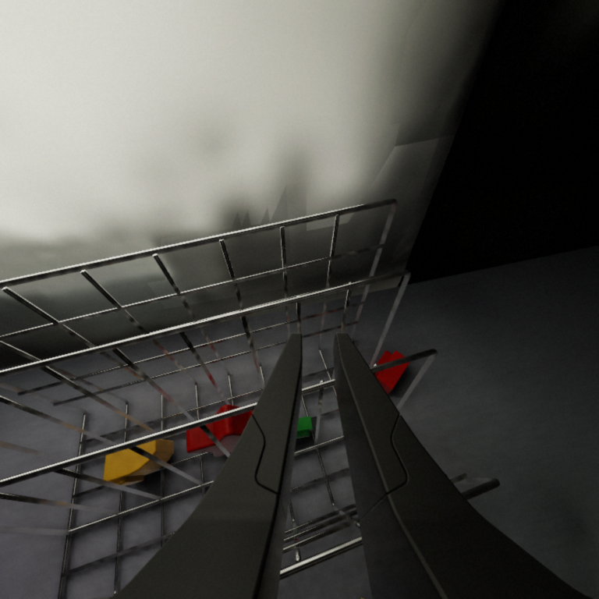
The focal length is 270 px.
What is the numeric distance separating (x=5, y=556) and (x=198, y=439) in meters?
0.15

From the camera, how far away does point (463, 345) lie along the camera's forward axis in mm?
263

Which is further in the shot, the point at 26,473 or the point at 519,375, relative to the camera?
the point at 519,375

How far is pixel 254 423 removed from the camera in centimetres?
6.8

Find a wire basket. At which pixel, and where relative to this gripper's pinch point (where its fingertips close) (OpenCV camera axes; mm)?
(292,568), offset (-9, 84, -1)

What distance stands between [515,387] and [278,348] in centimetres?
21.4

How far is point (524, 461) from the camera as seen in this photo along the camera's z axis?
209 millimetres

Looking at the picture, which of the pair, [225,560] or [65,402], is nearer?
[225,560]

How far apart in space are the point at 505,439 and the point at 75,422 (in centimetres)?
34.8

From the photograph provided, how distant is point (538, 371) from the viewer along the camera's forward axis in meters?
0.25

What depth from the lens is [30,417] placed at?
0.23m

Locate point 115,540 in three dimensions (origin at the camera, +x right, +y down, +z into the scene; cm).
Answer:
(-12.3, 16.1, 18.3)

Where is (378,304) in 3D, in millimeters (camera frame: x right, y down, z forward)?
(84, 5, 290)

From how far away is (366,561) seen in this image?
7.6cm

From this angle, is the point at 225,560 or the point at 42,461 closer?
the point at 225,560

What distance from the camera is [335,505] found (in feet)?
0.64

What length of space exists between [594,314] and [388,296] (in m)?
0.21

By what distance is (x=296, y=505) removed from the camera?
0.19 meters
